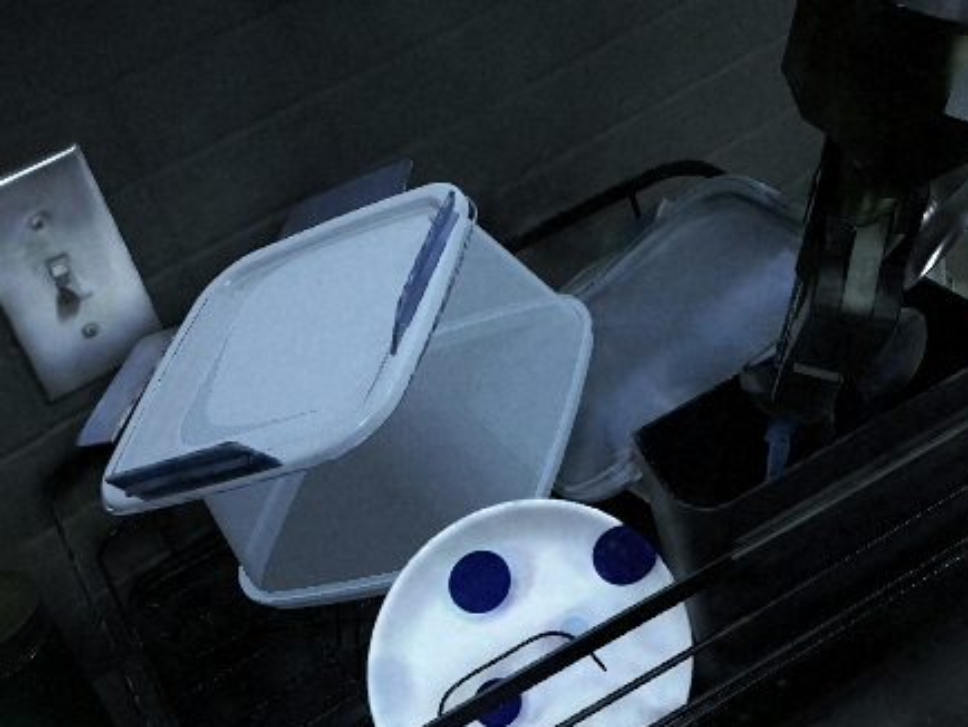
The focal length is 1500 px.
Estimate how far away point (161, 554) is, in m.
0.811
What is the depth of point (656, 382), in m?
0.701
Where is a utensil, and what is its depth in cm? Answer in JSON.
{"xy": [962, 215], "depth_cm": 59.1}
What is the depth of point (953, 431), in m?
0.601
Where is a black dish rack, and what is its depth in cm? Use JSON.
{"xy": [304, 710], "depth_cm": 73.4}
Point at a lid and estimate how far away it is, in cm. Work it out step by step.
Pixel: (382, 284)
Opposite edges: (112, 512), (471, 201)
Span in pixels = √((471 − 112)² + (512 − 201)²) = 475 px
Actual span ≈ 20.7 cm
Distance = focal length × actual span / span in pixels = 1500 × 20.7 / 475 = 65.4 cm
